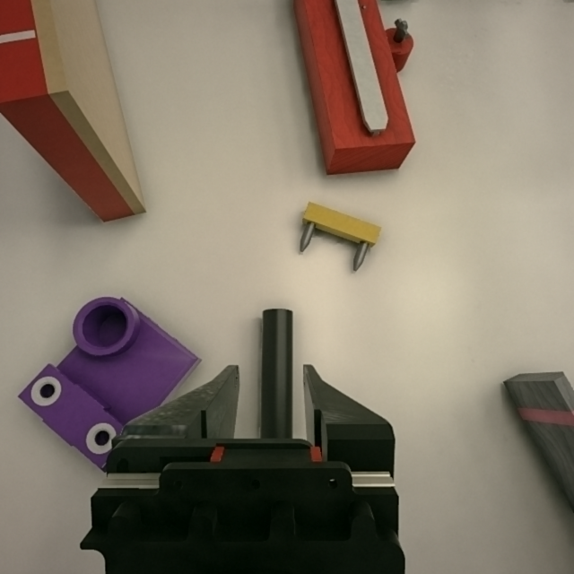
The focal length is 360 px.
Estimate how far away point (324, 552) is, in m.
0.088
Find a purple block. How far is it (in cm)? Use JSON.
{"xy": [117, 368], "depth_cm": 21.1}
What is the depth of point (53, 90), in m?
0.150
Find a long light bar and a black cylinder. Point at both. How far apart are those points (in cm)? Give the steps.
Long light bar: at (353, 44), depth ≈ 26.0 cm
Black cylinder: at (273, 363), depth ≈ 21.6 cm
Difference across the image ≈ 22.8 cm
Depth difference = 26.0 - 21.6 = 4.4 cm
Distance = sqrt(difference across the image^2 + depth difference^2) = sqrt(22.8^2 + 4.4^2) = 23.2 cm
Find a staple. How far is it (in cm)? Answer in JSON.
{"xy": [320, 213], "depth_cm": 25.2}
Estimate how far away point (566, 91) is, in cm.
31.6
